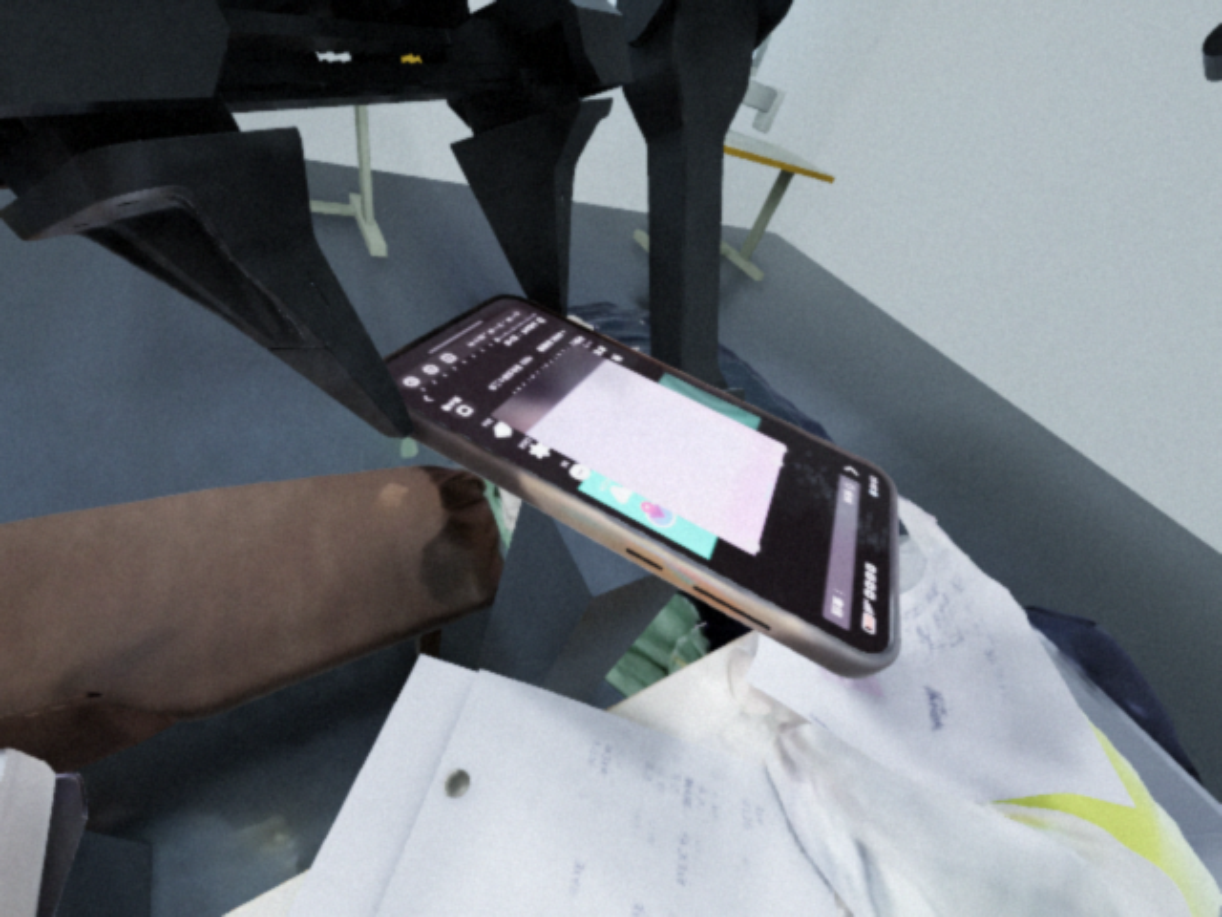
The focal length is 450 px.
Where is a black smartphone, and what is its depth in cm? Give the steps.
Position in the image: (619, 438)
Endpoints: (429, 332), (899, 593)
Apparent size = √((899 - 429)² + (593 - 332)²) = 538 px
Actual size ≈ 16.9 cm
Distance from the camera = focal length · actual size / apparent size = 450 · 16.9 / 538 = 14.1 cm
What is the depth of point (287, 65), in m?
0.095
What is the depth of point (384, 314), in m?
1.742
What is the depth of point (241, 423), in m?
1.228
